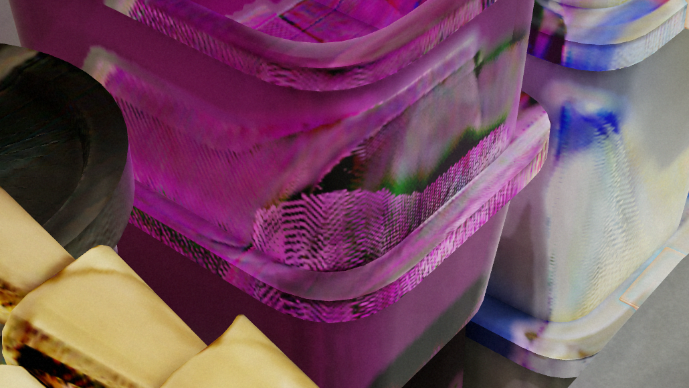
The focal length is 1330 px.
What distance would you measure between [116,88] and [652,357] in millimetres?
492

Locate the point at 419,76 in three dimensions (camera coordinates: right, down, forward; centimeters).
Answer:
(4.7, -7.4, 83.2)

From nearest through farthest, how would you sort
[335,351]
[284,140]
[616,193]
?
[284,140], [335,351], [616,193]

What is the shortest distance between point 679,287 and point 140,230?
47.4 cm

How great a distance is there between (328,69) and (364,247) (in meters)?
0.169

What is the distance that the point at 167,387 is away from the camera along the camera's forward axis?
48.3 cm

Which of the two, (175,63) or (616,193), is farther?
(616,193)

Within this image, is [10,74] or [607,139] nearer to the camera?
[10,74]

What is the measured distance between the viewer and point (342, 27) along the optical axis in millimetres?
1082

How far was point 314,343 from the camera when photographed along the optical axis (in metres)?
0.938

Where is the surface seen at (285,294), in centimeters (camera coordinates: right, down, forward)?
(-3.9, 6.6, 88.0)

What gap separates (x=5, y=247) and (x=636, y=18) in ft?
2.061

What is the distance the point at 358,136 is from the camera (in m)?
0.819

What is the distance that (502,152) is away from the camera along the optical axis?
3.253 feet

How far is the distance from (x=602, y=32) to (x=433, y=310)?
24.8 centimetres

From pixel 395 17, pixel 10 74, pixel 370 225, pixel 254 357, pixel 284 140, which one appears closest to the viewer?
pixel 254 357

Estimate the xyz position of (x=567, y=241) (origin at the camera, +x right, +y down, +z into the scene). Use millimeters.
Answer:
(197, 42, 1176)

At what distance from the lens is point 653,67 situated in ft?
3.575

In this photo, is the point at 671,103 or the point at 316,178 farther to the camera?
the point at 671,103

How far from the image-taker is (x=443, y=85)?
86.5 cm

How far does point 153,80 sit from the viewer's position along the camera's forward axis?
88.2cm

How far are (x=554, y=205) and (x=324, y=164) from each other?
1.239 feet

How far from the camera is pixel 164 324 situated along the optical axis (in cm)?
51.2
